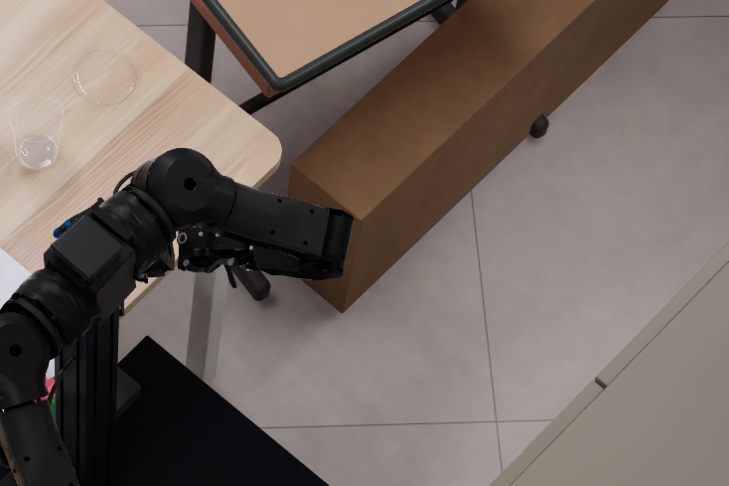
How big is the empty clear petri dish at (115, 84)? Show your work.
Real size ~ 9.6 cm
Opposite edges: (71, 78), (136, 78)
Apparent size = 136 - 71 = 65 px
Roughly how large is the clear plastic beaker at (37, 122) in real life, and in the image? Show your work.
Real size ~ 11.3 cm
Opposite edges: (37, 95), (37, 169)
Apparent size = 169 - 95 = 74 px
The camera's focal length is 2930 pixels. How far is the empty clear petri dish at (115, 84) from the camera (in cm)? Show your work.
Distance from the camera = focal length * real size / apparent size = 2930 * 9.6 / 65 = 432.7 cm
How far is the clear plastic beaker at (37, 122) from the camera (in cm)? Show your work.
Distance from the camera = focal length * real size / apparent size = 2930 * 11.3 / 74 = 447.4 cm
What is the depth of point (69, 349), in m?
3.770
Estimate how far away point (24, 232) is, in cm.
418.7
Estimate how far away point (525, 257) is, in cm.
507.5
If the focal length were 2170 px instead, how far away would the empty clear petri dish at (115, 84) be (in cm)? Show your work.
Distance from the camera = focal length * real size / apparent size = 2170 * 9.6 / 65 = 320.5 cm
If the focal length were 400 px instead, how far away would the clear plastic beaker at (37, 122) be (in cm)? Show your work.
Distance from the camera = focal length * real size / apparent size = 400 * 11.3 / 74 = 61.1 cm
